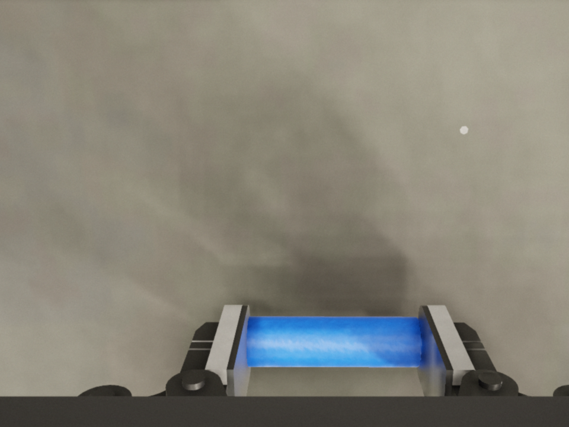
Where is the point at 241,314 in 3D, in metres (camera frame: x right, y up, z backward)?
(-0.012, -0.027, -0.172)

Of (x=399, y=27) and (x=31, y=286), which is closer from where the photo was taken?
(x=399, y=27)

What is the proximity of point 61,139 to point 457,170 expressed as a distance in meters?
0.114

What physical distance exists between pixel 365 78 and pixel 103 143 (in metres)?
0.077

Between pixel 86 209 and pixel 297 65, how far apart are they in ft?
0.247

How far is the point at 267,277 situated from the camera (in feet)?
0.634

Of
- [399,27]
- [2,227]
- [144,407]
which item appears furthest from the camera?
[2,227]

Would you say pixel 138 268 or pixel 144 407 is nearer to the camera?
pixel 144 407

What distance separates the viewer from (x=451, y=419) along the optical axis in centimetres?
1.8

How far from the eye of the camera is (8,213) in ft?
0.623

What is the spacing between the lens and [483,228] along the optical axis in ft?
0.609

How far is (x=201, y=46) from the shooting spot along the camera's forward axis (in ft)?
0.568

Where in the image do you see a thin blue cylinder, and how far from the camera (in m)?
(376, 339), 0.172 m

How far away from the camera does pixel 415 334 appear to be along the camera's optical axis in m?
0.172

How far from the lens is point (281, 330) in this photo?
17.4cm

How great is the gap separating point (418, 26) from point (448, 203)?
5.1cm

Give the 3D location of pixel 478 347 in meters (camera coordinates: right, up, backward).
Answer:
(0.050, -0.035, -0.160)

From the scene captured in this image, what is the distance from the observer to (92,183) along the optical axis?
7.33 inches
